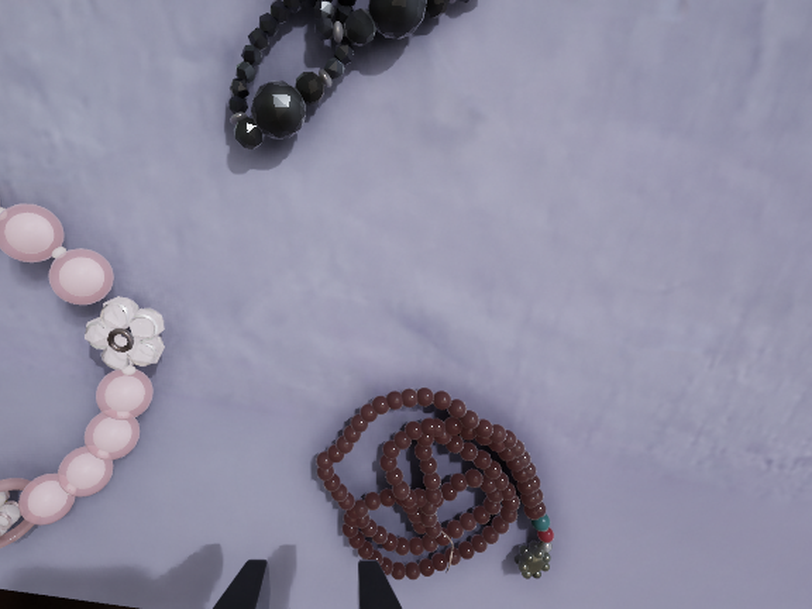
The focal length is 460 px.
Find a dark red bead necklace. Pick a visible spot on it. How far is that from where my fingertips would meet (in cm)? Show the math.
Where the fingertips would meet: at (313, 577), depth ≈ 9.4 cm
Dark red bead necklace: at (508, 443), depth ≈ 11.8 cm
Ahead = object depth - fingertip depth = 11.8 - 9.4 = 2.4 cm
Right of the fingertips ≈ 4.9 cm
Down from the fingertips ≈ -2.1 cm
Distance = sqrt(ahead^2 + right^2 + down^2) = sqrt(2.4^2 + 4.9^2 + (-2.1)^2) = 5.8 cm
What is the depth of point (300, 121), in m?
0.092
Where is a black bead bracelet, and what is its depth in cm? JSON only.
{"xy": [281, 120], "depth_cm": 8.9}
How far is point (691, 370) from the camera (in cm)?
11.8
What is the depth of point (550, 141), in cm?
10.0
